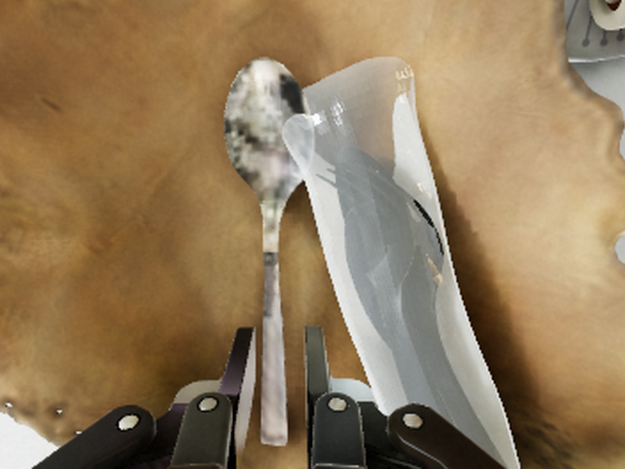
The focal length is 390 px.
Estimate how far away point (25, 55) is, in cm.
12.3
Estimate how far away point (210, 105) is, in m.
0.143
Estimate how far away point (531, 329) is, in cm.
13.8
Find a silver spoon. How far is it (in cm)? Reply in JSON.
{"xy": [279, 174], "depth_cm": 15.4}
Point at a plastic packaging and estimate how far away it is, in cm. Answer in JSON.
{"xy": [391, 334], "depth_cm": 13.0}
